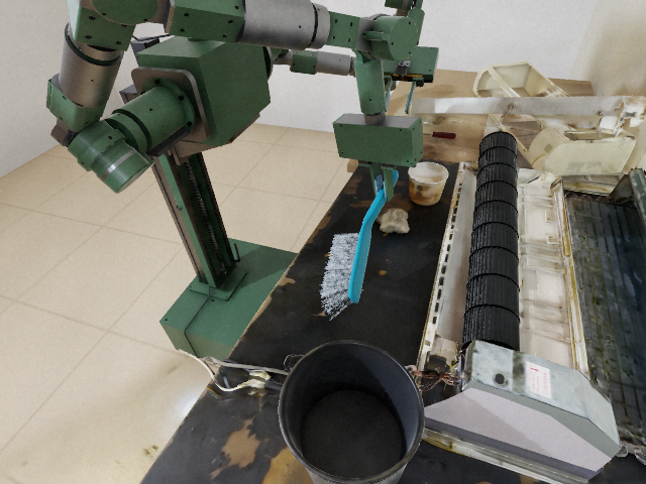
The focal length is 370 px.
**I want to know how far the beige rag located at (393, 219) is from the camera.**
~98 cm

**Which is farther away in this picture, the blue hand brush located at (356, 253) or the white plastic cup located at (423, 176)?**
the white plastic cup

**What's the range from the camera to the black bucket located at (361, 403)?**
~59 cm

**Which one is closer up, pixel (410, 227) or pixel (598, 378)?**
pixel (598, 378)

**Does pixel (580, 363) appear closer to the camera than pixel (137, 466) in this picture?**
yep

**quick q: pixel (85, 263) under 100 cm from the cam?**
nope

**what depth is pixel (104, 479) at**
~126 cm

